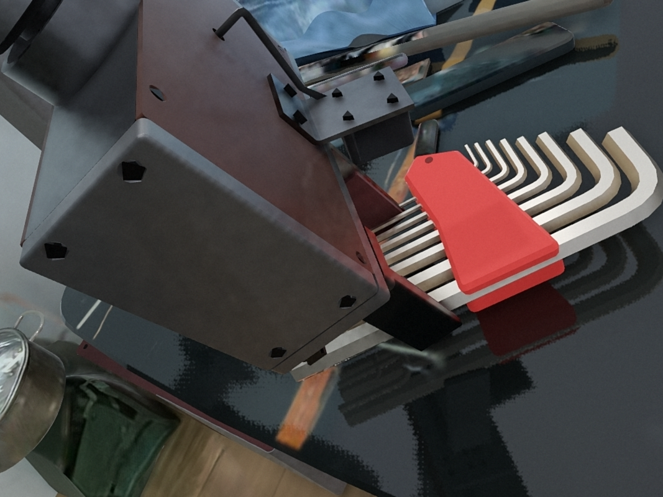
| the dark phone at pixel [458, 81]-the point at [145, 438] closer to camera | the dark phone at pixel [458, 81] |
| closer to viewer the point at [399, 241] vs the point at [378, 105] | the point at [378, 105] |
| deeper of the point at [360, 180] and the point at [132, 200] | the point at [360, 180] |
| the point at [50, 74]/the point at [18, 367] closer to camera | the point at [50, 74] |
